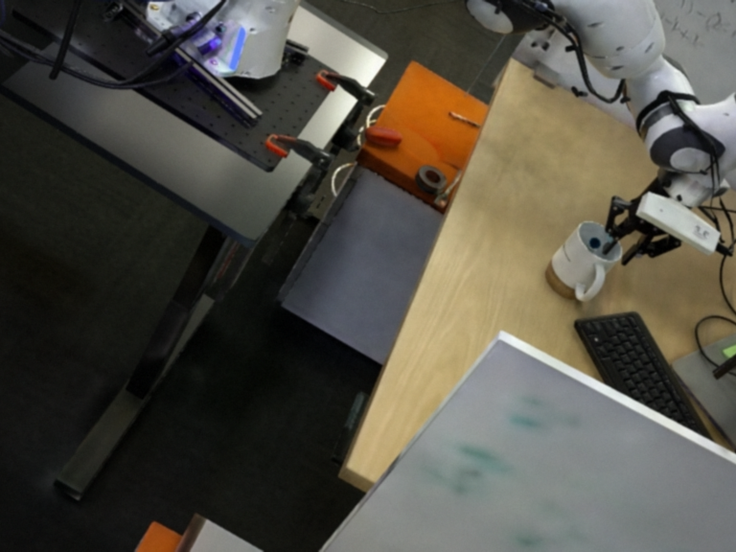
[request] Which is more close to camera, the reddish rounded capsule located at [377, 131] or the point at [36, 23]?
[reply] The point at [36, 23]
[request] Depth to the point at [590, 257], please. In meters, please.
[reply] Roughly 1.89 m
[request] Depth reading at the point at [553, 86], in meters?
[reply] Roughly 2.39 m
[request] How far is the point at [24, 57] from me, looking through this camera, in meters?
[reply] Roughly 1.66 m
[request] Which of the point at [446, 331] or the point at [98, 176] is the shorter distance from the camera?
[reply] The point at [446, 331]
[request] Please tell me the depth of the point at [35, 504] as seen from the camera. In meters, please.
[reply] Roughly 2.17 m
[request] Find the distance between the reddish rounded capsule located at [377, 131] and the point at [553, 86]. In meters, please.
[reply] Roughly 0.38 m
